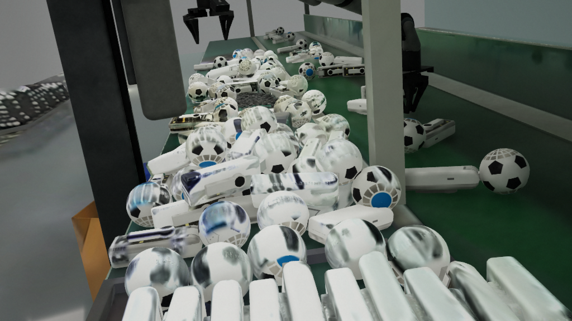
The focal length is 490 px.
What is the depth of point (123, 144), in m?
1.05
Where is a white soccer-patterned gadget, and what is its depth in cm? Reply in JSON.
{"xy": [505, 163], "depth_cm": 65.3}
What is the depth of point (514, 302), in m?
0.41
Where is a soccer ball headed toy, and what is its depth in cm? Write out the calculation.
Position in the image: (281, 155)
Edges: (183, 194), (293, 145)
Size in the image = √((293 − 183)² + (194 − 145)²) = 120 px
Real size ≈ 17.5 cm
Depth = focal length × real size ÷ size in the image = 490 × 17.5 ÷ 120 = 71.5 cm
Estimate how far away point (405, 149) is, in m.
0.87
